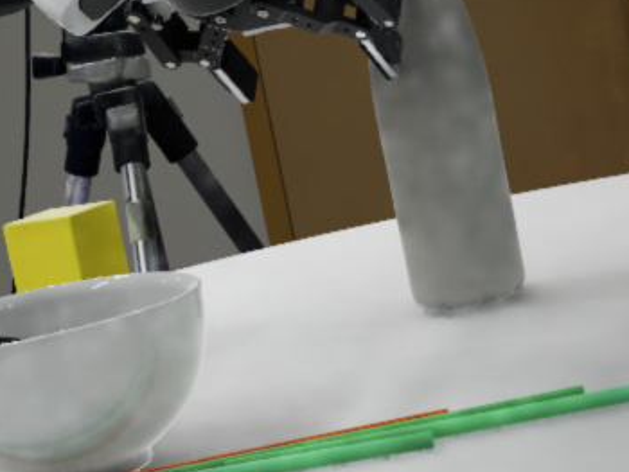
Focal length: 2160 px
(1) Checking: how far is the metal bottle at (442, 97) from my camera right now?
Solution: 126 cm
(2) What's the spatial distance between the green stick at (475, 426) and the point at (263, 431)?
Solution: 13 cm
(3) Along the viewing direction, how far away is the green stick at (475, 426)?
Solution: 98 cm
